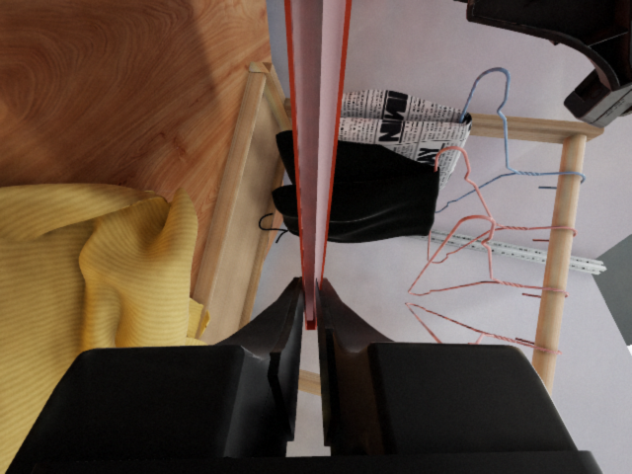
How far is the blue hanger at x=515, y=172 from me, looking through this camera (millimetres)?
456mm.

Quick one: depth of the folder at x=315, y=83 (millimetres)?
54mm.

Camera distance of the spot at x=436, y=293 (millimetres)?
723mm.

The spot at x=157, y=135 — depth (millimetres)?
286mm.

